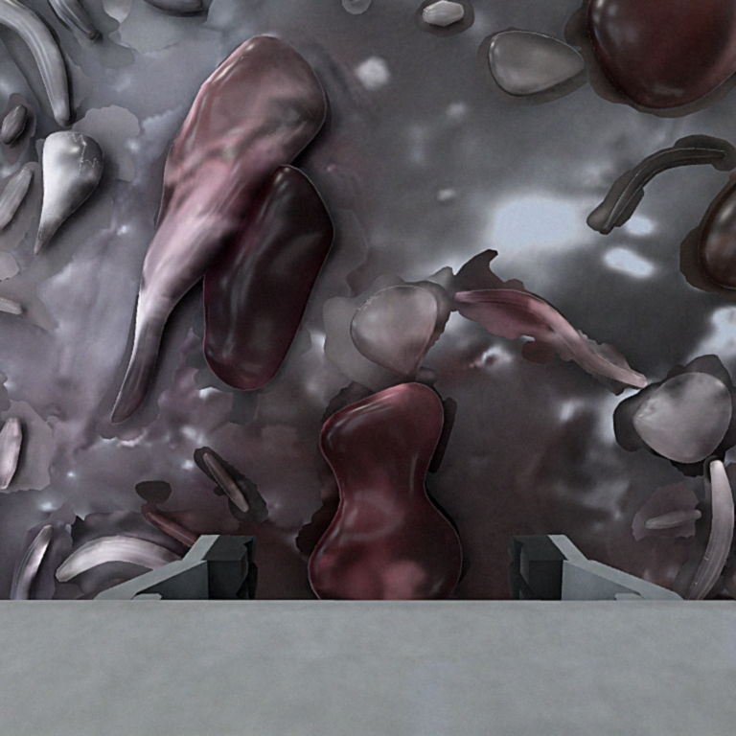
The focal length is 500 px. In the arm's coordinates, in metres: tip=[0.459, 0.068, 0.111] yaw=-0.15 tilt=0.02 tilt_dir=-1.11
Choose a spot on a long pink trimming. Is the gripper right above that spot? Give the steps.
Long pink trimming: pixel (208, 171)
Going straight down, the gripper lands at: (379, 519)
Offset right in the image ≈ -0.052 m
Offset up in the image ≈ 0.111 m
Image right, in the arm's axes = (cos(yaw), sin(yaw)) = (cos(-0.15), sin(-0.15)) = (0.989, -0.149)
Image up, in the arm's axes = (-sin(yaw), cos(yaw)) = (0.149, 0.989)
Move = offset right × image right + offset up × image up = -0.052 × (0.989, -0.149) + 0.111 × (0.149, 0.989) = (-0.035, 0.118) m
Goal = tip + move = (0.459, 0.068) + (-0.035, 0.118) = (0.424, 0.186) m
Distance to move = √((-0.035)² + 0.118²) = 0.123 m
Lined up (within 0.02 m)? 0.123 ≥ 0.02, so no
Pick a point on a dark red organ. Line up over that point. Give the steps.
Dark red organ: pixel (391, 441)
Going straight down, the gripper lands at: (379, 519)
Offset right in the image ≈ 0.004 m
Offset up in the image ≈ 0.027 m
Image right, in the arm's axes = (cos(yaw), sin(yaw)) = (cos(-0.15), sin(-0.15)) = (0.989, -0.149)
Image up, in the arm's axes = (-sin(yaw), cos(yaw)) = (0.149, 0.989)
Move = offset right × image right + offset up × image up = 0.004 × (0.989, -0.149) + 0.027 × (0.149, 0.989) = (0.008, 0.026) m
Goal = tip + move = (0.459, 0.068) + (0.008, 0.026) = (0.467, 0.094) m
Distance to move = √(0.008² + 0.026²) = 0.027 m
Already lined up (within 0.02 m)? 0.027 ≥ 0.02, so no
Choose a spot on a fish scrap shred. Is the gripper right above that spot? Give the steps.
Fish scrap shred: pixel (34, 583)
Going straight down, the gripper lands at: (379, 519)
Offset right in the image ≈ -0.124 m
Offset up in the image ≈ -0.029 m
Image right, in the arm's axes = (cos(yaw), sin(yaw)) = (cos(-0.15), sin(-0.15)) = (0.989, -0.149)
Image up, in the arm's axes = (-sin(yaw), cos(yaw)) = (0.149, 0.989)
Move = offset right × image right + offset up × image up = -0.124 × (0.989, -0.149) + (-0.029) × (0.149, 0.989) = (-0.127, -0.010) m
Goal = tip + move = (0.459, 0.068) + (-0.127, -0.010) = (0.332, 0.058) m
Distance to move = √((-0.127)² + (-0.010)²) = 0.127 m
Lined up (within 0.02 m)? 0.127 ≥ 0.02, so no
